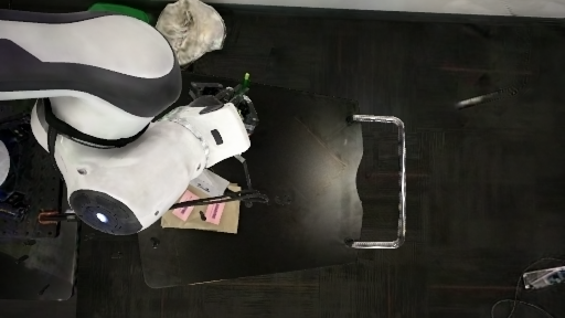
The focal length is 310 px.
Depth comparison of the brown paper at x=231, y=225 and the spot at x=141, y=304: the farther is the spot at x=141, y=304.
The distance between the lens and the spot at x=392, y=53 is 1.76 m.
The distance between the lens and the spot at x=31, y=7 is 1.69 m.
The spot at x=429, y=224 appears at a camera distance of 1.73 m.
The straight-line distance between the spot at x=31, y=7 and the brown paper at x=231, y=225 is 1.86 m.
